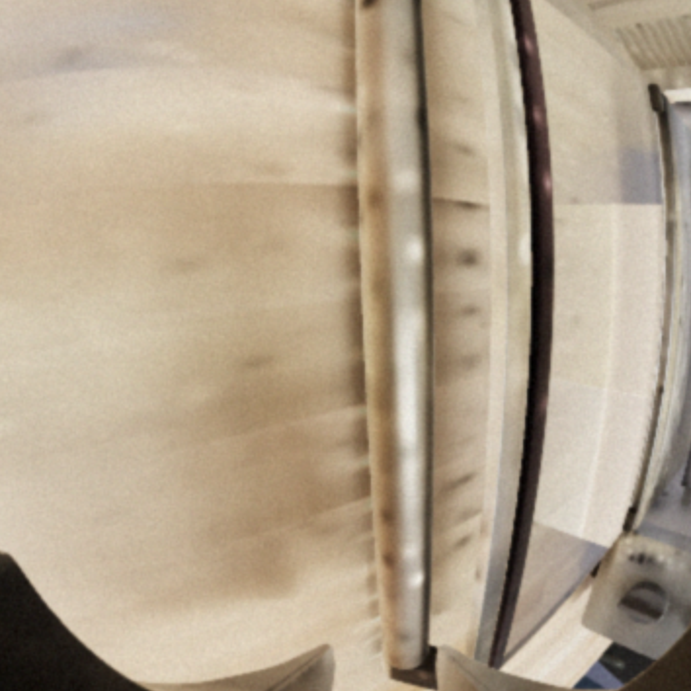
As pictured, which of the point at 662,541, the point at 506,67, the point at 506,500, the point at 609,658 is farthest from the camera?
the point at 609,658

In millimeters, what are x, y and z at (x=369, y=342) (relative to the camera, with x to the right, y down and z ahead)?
(6, -1, 107)

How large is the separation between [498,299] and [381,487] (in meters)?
0.063

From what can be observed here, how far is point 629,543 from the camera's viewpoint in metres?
0.206

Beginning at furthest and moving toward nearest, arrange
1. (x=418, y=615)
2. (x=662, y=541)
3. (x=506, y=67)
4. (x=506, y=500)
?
(x=662, y=541), (x=418, y=615), (x=506, y=500), (x=506, y=67)

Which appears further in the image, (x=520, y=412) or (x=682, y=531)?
(x=682, y=531)

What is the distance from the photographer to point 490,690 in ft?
0.152

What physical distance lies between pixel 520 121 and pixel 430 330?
2.35 inches

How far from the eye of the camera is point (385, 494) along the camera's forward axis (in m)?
0.112

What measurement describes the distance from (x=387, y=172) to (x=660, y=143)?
0.196 metres

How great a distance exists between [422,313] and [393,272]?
0.51 inches

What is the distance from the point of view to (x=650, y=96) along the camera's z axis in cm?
15.2

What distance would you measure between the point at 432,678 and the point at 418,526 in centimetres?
8.2

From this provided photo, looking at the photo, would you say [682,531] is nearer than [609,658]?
Yes

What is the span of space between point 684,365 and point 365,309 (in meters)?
0.257

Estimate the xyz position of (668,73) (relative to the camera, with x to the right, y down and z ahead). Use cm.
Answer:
(18.2, -16.8, 14.4)

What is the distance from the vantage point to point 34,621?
0.052ft

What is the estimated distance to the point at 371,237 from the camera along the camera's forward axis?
3.93 inches

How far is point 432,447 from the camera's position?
112 millimetres

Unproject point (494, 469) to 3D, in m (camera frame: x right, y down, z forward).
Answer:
(0.038, 0.032, 0.095)

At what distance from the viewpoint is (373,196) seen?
97 millimetres

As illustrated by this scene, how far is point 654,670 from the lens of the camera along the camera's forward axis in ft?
0.047

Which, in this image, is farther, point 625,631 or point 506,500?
point 625,631
